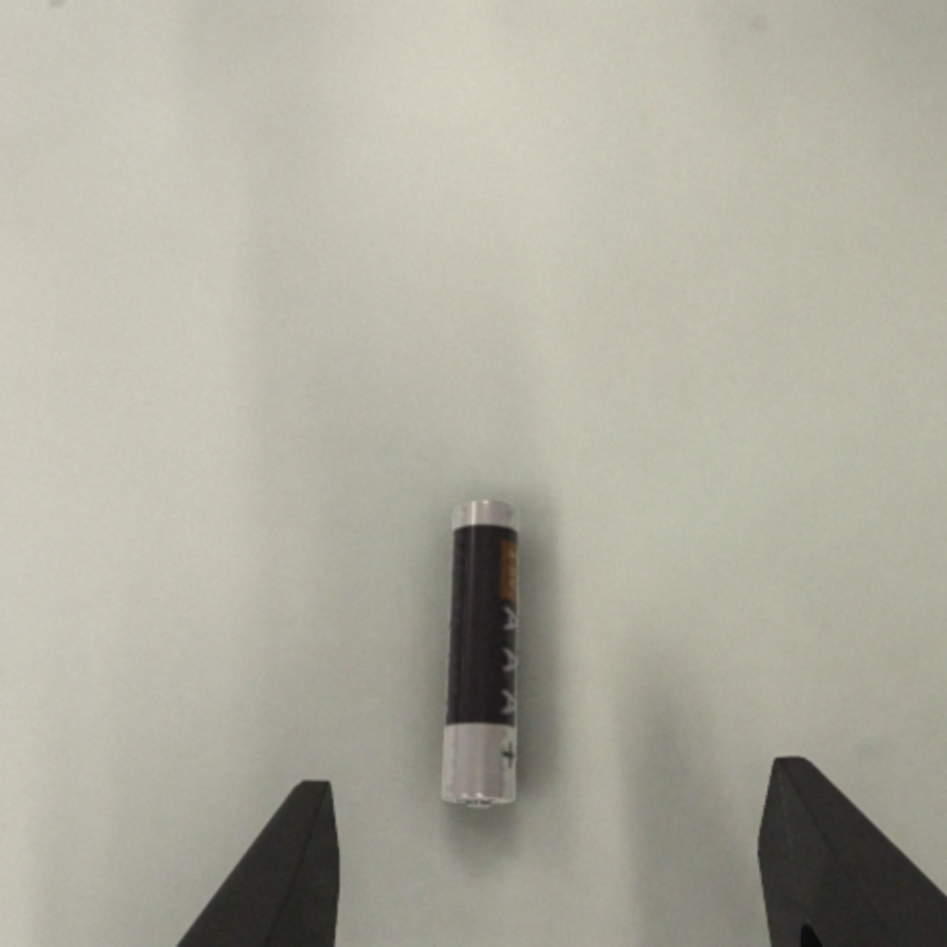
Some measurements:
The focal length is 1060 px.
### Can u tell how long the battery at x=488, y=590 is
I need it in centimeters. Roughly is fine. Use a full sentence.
The real-world length of the battery at x=488, y=590 comes to approximately 4 cm.

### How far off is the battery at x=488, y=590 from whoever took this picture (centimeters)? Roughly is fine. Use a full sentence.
The distance from the camera to the battery at x=488, y=590 comes out to 15 cm.

